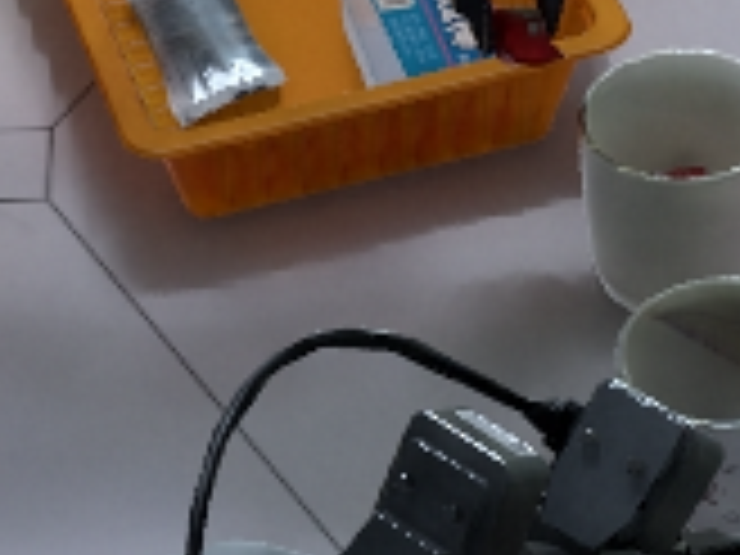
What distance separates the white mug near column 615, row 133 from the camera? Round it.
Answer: 3.0m
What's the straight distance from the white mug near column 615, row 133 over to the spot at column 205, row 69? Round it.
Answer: 0.2m
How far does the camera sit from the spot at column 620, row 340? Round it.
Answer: 2.9m
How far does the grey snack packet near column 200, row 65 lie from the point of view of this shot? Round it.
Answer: 3.1m
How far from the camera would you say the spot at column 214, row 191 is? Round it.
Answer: 3.0m
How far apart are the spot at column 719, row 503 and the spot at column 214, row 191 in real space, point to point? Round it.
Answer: 0.3m
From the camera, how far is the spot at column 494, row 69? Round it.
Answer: 3.0m
